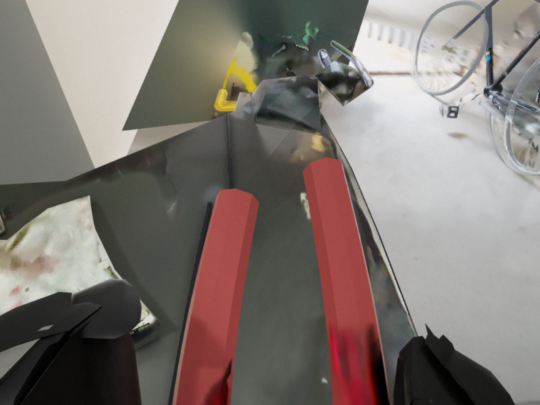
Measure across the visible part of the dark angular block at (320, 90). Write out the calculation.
Actual span ≈ 15.9 cm
Edges: (264, 123), (364, 66)
Span in the image = √((364 − 264)² + (123 − 66)²) = 115 px
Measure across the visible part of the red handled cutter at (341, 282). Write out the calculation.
Actual span ≈ 1.3 cm
Edges: (321, 285), (369, 279)
Span in the image = √((369 − 321)² + (285 − 279)²) = 48 px
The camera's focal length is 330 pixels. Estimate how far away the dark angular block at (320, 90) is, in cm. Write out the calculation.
Depth = focal length × actual span ÷ span in the image = 330 × 15.9 ÷ 115 = 45.6 cm
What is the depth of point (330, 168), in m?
0.10
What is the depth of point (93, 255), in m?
0.25
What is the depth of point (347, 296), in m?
0.09
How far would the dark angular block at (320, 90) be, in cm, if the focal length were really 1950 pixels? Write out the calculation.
Depth = focal length × actual span ÷ span in the image = 1950 × 15.9 ÷ 115 = 269.6 cm
